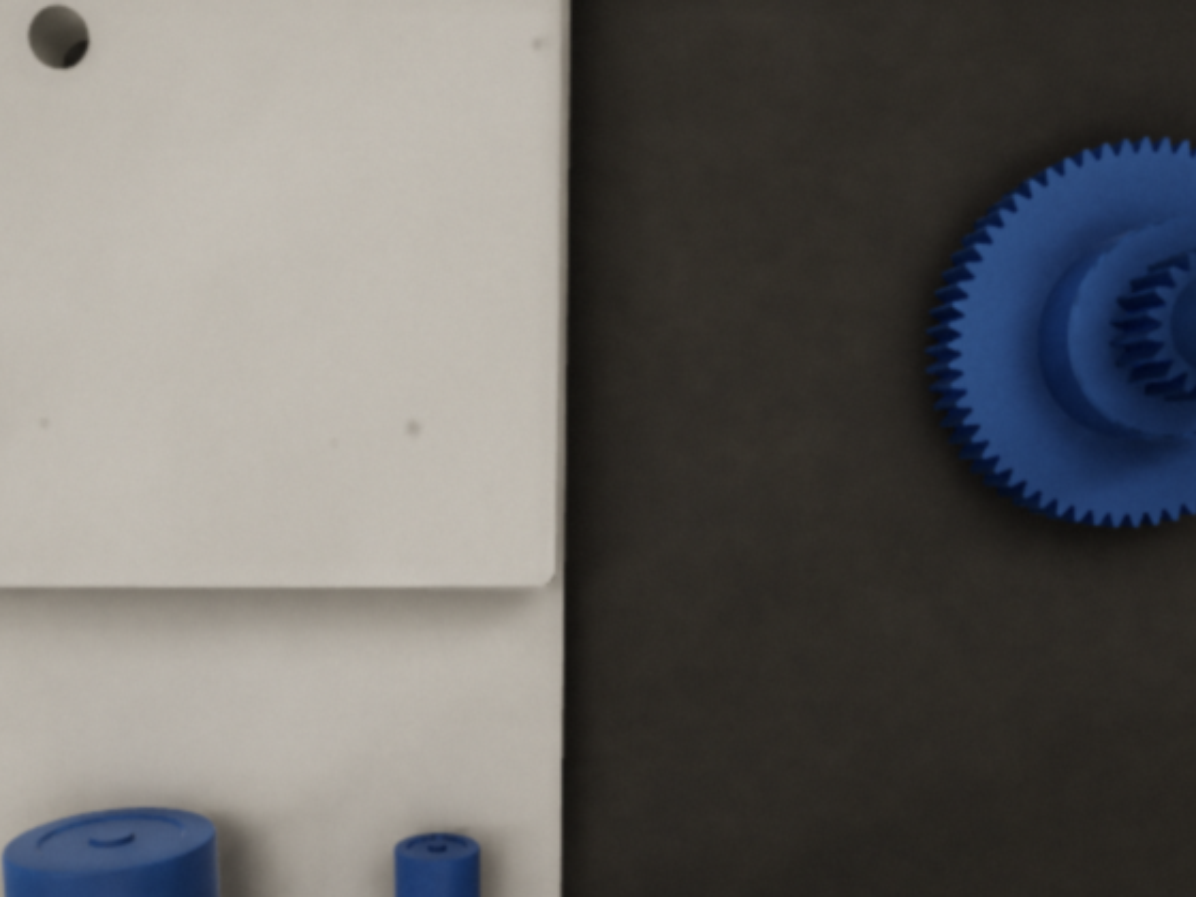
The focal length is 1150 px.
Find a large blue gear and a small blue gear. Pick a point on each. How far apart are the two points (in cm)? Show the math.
Large blue gear: pixel (1013, 366), depth ≈ 18.9 cm
Small blue gear: pixel (1167, 302), depth ≈ 16.7 cm
Difference across the image ≈ 1.3 cm
Depth difference = 18.9 - 16.7 = 2.2 cm
Straight-line distance = √(difference across the image² + depth difference²) = √(1.3² + 2.2²) = 2.6 cm
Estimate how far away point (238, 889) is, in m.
0.204
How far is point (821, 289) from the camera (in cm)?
19.7
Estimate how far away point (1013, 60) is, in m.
0.192
